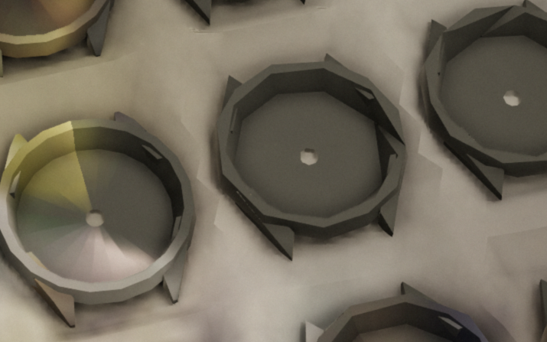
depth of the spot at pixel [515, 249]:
0.527 m.
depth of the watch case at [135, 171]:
0.534 m.
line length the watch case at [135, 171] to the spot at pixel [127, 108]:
0.018 m.
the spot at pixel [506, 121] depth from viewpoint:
0.548 m.
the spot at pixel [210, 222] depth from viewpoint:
0.524 m.
